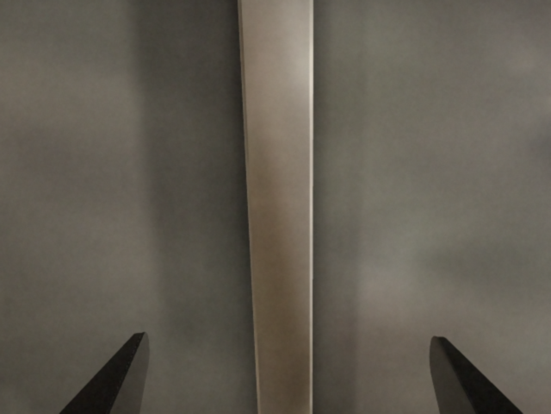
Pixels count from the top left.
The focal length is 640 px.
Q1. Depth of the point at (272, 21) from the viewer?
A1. 115 millimeters

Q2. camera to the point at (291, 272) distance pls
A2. 139 millimeters

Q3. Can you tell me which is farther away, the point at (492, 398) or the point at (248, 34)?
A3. The point at (248, 34)

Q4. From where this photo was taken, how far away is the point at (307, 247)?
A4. 136 millimeters

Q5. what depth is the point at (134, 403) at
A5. 101 millimeters

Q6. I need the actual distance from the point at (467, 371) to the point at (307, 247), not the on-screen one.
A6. 48 millimeters

